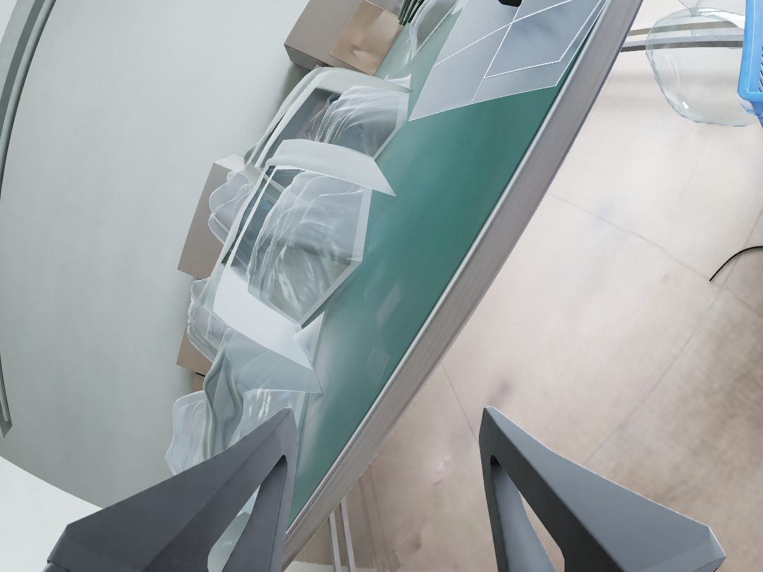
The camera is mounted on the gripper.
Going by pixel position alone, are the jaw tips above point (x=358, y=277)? No.
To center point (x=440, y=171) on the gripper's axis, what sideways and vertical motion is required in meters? Move 0.035 meters right and 0.057 meters up to align with point (x=440, y=171).
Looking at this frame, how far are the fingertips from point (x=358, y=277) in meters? It measures 0.236 meters.
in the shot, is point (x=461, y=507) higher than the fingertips No.
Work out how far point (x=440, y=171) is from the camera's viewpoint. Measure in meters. It's about 0.255 meters away.
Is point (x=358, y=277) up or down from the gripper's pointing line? To aim directly at point (x=358, y=277), the end effector must shift, in its own frame, down.
